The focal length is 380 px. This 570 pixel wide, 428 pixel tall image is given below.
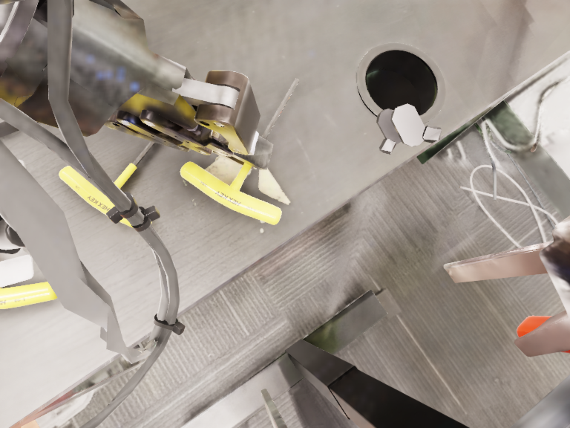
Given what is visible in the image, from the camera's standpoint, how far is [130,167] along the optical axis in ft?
0.99

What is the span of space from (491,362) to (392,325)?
0.30 meters

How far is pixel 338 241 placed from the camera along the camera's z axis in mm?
1098

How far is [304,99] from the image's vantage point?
1.141ft

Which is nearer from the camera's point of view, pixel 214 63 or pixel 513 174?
pixel 214 63

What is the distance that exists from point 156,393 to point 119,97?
94.1 cm

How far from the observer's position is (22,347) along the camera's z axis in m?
0.27

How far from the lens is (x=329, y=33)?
36.8 centimetres

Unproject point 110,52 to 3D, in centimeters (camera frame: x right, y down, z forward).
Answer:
(-7.5, -7.0, 16.6)

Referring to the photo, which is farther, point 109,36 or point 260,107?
point 260,107

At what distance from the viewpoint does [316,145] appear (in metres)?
0.34

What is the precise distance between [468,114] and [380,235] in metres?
0.77

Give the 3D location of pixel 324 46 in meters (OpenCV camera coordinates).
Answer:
(0.038, -0.159, 0.364)

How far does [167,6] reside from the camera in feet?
1.15

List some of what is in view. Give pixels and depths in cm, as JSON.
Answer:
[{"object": "yellow wrench", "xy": [257, 206], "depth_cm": 27.5}]

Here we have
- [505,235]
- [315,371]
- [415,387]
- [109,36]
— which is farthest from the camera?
[505,235]

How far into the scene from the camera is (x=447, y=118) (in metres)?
0.36

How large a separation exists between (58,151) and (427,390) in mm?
1137
